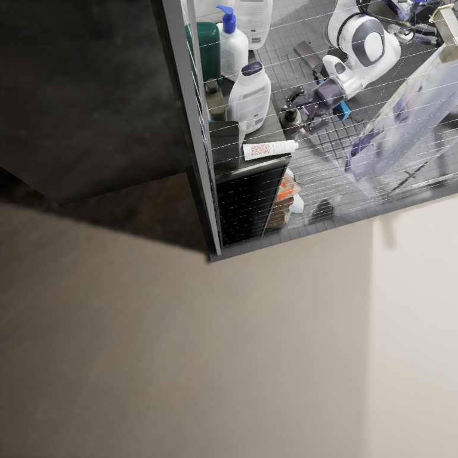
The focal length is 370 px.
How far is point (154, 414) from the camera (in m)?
1.716
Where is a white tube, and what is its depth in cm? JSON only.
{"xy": [263, 153], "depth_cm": 92.9}
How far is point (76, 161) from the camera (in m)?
1.575
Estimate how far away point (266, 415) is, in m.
1.705
